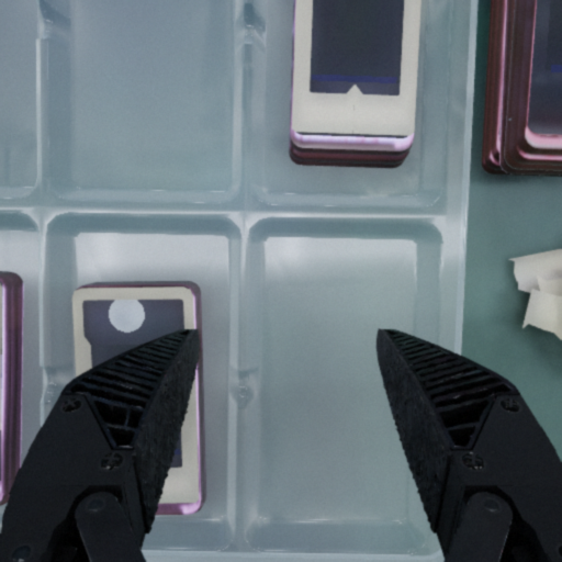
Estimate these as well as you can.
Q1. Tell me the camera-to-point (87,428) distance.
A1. 11.9 cm

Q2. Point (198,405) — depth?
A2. 21.5 cm

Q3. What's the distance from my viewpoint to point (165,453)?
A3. 13.7 cm

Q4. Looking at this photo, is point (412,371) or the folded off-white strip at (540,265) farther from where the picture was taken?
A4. The folded off-white strip at (540,265)

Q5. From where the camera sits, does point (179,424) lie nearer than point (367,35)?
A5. Yes

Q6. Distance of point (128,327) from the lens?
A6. 21.1 cm

